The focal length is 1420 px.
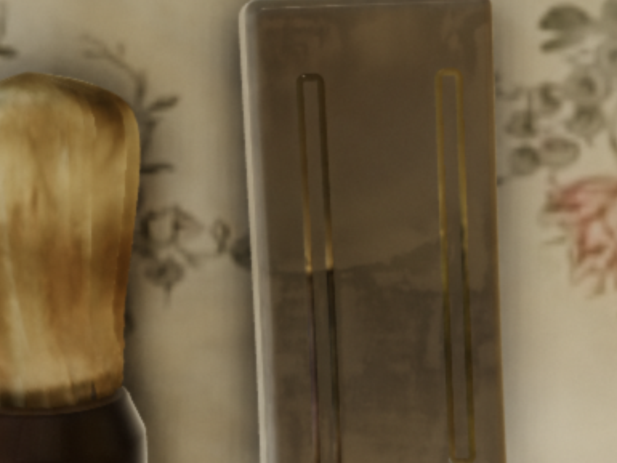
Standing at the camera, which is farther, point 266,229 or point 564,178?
point 564,178

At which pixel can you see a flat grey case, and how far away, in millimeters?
[346,332], 251 millimeters

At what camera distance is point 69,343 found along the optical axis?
24.5cm

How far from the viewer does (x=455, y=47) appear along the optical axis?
0.821 feet

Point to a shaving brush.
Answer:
[53,386]

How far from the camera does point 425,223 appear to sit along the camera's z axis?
0.826ft

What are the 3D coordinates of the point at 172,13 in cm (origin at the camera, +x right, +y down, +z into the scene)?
(-2.5, -3.9, 25.6)

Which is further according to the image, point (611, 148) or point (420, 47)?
point (611, 148)

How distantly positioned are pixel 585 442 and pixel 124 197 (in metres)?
0.102

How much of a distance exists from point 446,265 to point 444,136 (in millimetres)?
23

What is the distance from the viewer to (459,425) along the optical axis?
25.6 cm

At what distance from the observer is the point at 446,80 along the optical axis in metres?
0.250

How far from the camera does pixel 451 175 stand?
0.252 m

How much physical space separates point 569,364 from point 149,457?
8.2 cm

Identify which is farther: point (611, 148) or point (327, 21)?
point (611, 148)

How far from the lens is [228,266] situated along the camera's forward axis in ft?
0.860

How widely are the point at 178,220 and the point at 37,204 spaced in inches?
1.35

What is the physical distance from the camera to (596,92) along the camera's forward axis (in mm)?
269

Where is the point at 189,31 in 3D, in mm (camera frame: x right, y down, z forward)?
(-22, -36, 257)
